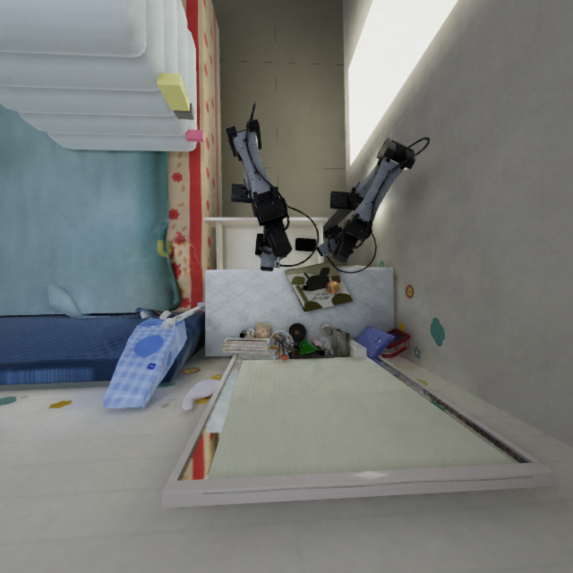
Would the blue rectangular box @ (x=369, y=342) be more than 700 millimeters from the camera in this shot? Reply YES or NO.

YES

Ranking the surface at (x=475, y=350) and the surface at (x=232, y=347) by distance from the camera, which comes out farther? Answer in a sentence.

In terms of distance to the camera, between the surface at (x=475, y=350) and the surface at (x=232, y=347) the larger belongs to the surface at (x=232, y=347).

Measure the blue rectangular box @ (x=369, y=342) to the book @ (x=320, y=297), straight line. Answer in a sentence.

The real-world distance between the blue rectangular box @ (x=369, y=342) and the book @ (x=320, y=297) is approximately 287 millimeters.

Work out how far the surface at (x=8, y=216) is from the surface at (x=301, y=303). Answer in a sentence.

The straight-line distance between the surface at (x=8, y=216) and the surface at (x=301, y=303) is 1515 millimeters.

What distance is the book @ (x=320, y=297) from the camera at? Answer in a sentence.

Seen from the camera, the book @ (x=320, y=297) lies at a depth of 1131 millimeters.

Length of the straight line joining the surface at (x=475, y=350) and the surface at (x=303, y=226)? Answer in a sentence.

The surface at (x=475, y=350) and the surface at (x=303, y=226) are 893 millimeters apart.

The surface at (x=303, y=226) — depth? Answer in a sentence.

The range from the camera to the surface at (x=303, y=226) is 1298 millimeters.

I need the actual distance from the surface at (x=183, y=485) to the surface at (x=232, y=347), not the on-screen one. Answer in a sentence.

From the surface at (x=183, y=485) to the surface at (x=232, y=347) it is 695 millimeters.

